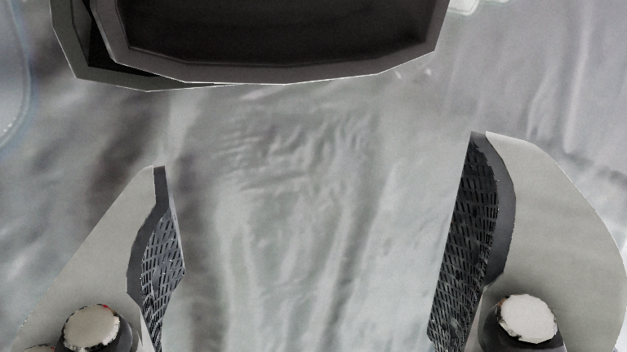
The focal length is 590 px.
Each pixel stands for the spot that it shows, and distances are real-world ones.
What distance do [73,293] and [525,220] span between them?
0.074 m

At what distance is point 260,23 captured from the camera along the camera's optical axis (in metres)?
0.296

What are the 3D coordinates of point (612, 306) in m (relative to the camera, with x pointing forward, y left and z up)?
(0.084, -0.043, -0.019)

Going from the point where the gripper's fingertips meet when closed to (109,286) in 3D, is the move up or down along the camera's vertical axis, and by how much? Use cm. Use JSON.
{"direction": "down", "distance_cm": 1.9}

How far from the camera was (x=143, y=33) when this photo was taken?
0.279 metres

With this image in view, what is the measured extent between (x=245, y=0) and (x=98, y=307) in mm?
230

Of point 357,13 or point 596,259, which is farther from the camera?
point 357,13

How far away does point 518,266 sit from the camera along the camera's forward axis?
0.085 metres

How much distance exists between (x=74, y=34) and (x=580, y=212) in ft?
0.808

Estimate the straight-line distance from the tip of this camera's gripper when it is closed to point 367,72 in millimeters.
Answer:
169

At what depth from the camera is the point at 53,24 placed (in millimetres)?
265

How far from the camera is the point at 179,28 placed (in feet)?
0.941

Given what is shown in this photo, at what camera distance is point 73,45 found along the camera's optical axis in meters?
0.272

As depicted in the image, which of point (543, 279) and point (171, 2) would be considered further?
point (171, 2)

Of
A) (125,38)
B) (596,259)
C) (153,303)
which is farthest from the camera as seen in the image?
(125,38)

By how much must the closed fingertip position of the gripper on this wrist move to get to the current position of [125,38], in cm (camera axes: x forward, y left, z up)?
(12.8, 8.4, 6.1)

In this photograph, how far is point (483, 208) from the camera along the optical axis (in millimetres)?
98

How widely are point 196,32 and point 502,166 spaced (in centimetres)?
22.4

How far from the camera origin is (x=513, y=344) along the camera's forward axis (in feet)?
0.254

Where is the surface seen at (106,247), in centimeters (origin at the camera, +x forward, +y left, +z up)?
(10.6, 3.7, -1.3)

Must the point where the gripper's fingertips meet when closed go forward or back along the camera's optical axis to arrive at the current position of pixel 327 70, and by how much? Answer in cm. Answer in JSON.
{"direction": "forward", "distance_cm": 15.4}

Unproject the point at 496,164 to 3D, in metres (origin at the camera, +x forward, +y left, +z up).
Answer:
(0.094, -0.029, 0.002)

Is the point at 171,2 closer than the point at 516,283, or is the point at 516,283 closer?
the point at 516,283

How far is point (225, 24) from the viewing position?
29.3cm

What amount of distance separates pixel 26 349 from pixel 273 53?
0.222m

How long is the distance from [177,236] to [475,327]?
0.205ft

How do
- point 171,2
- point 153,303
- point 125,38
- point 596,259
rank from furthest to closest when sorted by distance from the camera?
point 171,2
point 125,38
point 153,303
point 596,259
